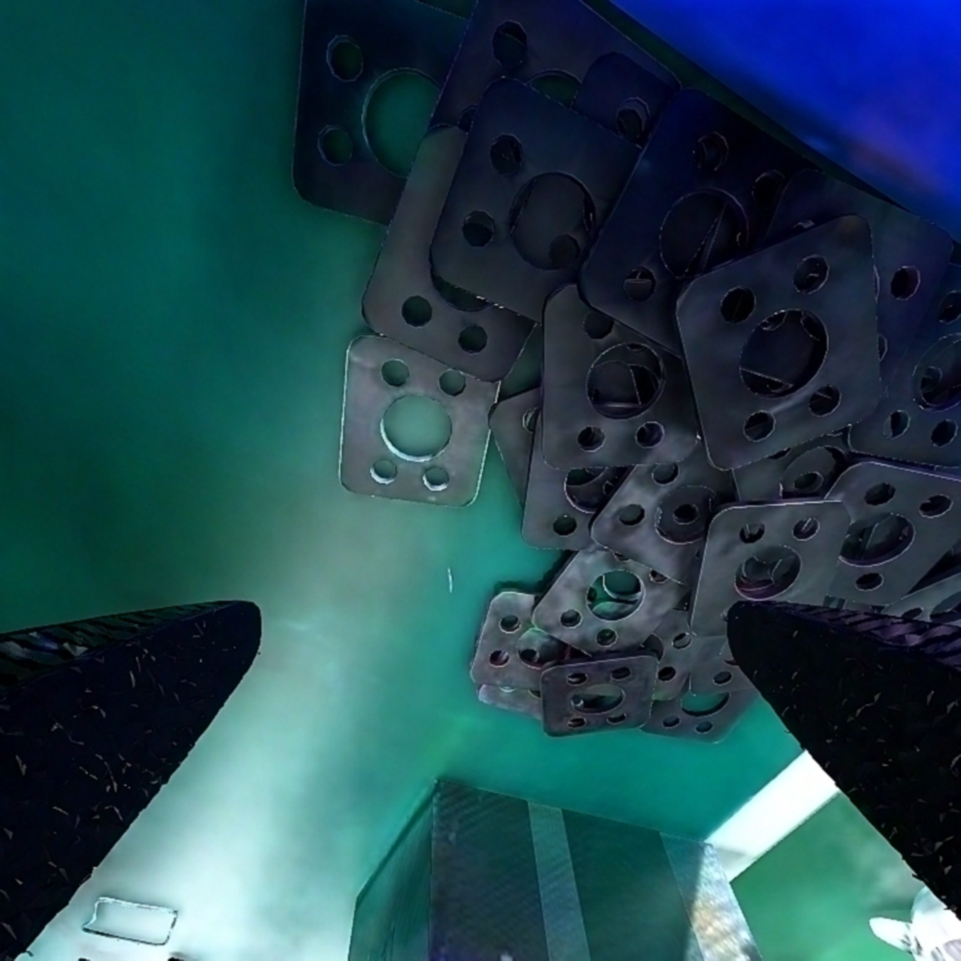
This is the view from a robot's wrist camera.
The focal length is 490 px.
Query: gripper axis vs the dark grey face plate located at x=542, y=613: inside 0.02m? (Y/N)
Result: N.
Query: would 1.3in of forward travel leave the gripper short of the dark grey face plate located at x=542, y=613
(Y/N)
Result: Y.
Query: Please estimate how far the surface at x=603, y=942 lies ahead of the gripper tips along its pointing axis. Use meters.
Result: 0.090m.
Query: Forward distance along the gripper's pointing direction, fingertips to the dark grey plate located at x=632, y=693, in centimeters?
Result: 9.5cm.
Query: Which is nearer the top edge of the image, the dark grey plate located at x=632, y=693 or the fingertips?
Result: The fingertips.
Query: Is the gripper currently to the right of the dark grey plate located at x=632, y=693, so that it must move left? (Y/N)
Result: N.
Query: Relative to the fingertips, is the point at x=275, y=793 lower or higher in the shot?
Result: Lower.
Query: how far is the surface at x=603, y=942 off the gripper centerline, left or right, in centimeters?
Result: 5.6cm to the right.
